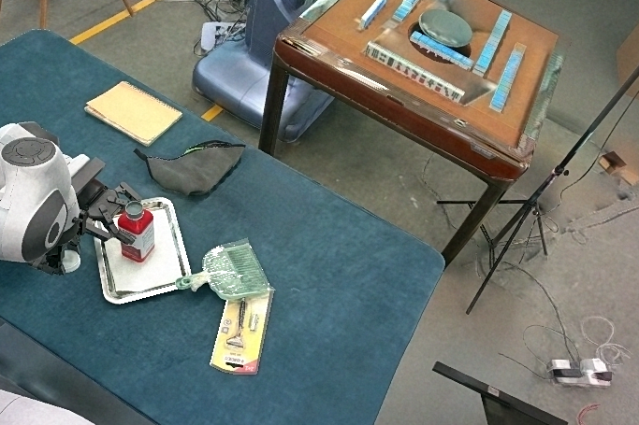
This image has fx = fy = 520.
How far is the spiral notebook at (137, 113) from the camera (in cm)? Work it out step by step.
Physical size ≈ 21.3 cm
Edge pixels: (102, 94), (166, 130)
Size in the image = √((166 − 102)² + (130 − 94)²) = 73 px
Distance from the camera = focal length × physical size ÷ size in the image = 520 × 21.3 ÷ 73 = 151.7 cm
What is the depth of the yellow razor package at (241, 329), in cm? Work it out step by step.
Physical size ≈ 10.2 cm
Edge pixels: (220, 325), (264, 334)
Size in the image = √((264 − 220)² + (334 − 325)²) = 45 px
Distance from the camera = focal length × physical size ÷ size in the image = 520 × 10.2 ÷ 45 = 117.9 cm
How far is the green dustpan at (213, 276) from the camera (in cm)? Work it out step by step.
Physical size ≈ 20.7 cm
Edge pixels: (176, 287), (259, 264)
Size in the image = √((259 − 176)² + (287 − 264)²) = 86 px
Distance from the camera = focal length × physical size ÷ size in the image = 520 × 20.7 ÷ 86 = 125.2 cm
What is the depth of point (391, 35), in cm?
203.4
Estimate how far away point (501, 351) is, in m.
2.130
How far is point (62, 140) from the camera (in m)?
1.374
